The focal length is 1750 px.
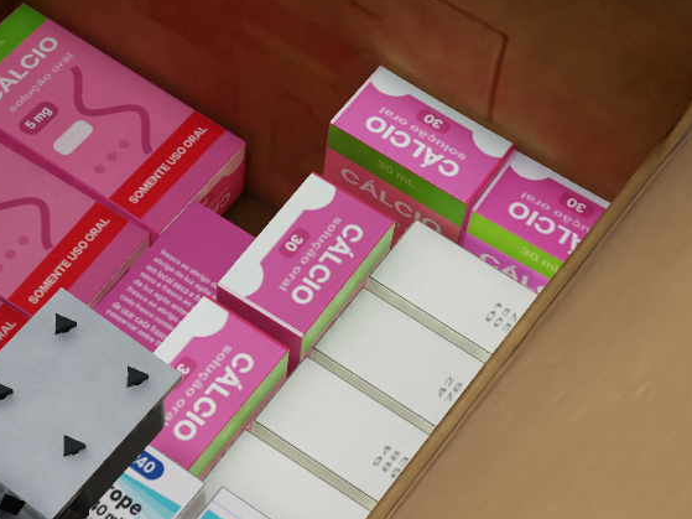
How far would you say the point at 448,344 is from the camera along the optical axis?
0.590 metres

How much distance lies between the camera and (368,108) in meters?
0.613

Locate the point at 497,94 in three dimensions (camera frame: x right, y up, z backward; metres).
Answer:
(0.051, 0.056, -0.593)

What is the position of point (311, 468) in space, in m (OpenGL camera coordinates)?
(-0.011, -0.068, -0.569)

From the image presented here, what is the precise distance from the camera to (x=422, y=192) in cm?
60.5

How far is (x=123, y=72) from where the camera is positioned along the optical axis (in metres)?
0.734

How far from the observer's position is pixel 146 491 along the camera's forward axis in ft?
1.701

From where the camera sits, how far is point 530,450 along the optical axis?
355 millimetres

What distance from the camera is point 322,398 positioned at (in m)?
0.576

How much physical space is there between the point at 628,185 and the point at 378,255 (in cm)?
17.4

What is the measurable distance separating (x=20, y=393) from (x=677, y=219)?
173mm

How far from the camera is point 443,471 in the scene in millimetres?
378

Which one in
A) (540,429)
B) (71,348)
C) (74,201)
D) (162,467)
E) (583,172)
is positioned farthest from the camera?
(74,201)

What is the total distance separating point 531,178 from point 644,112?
0.060m

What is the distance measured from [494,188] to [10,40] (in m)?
0.246

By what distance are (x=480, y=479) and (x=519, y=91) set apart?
9.80 inches

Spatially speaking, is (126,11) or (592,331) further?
(126,11)

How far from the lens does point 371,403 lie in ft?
1.892

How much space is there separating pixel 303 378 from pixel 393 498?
194 mm

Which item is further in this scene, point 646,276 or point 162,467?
point 162,467

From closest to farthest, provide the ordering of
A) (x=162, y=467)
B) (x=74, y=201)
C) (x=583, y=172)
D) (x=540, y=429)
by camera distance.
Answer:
1. (x=540, y=429)
2. (x=162, y=467)
3. (x=583, y=172)
4. (x=74, y=201)

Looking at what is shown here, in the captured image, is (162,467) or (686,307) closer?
(686,307)

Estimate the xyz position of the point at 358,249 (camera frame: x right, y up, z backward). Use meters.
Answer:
(0.004, 0.003, -0.588)
